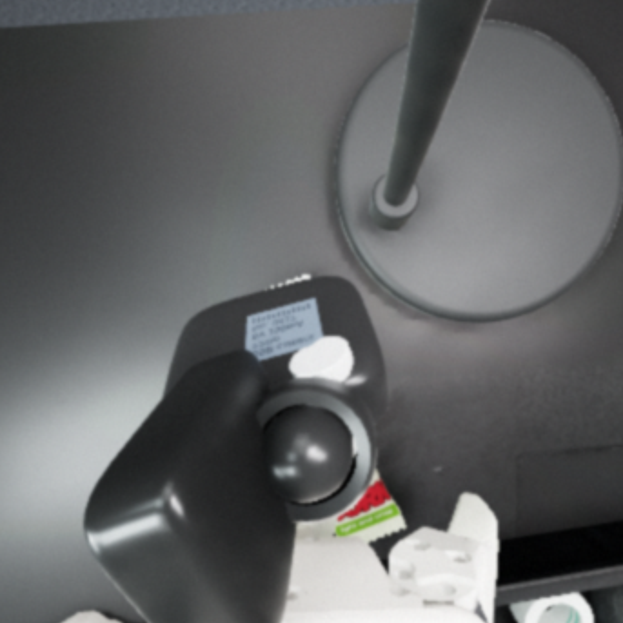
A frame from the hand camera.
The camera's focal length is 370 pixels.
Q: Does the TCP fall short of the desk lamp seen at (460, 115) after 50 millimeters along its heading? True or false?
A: false
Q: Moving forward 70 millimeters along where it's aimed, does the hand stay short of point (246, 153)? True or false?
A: false
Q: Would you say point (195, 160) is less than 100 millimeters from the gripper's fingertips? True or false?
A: false
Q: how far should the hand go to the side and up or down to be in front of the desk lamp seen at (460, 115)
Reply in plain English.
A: Shift it 46 millimeters to the right and 187 millimeters up.
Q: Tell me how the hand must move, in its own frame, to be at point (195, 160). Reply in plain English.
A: In the gripper's own frame, the offset from the fingertips to point (195, 160) is 101 millimeters to the left, 171 millimeters up and 47 millimeters forward.
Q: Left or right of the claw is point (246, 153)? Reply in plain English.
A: Easy: left.
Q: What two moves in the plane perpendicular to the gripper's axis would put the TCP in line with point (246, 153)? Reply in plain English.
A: In the end effector's frame, pointing the fingers straight at point (246, 153) calls for a shift of 72 millimeters to the left and 175 millimeters up.
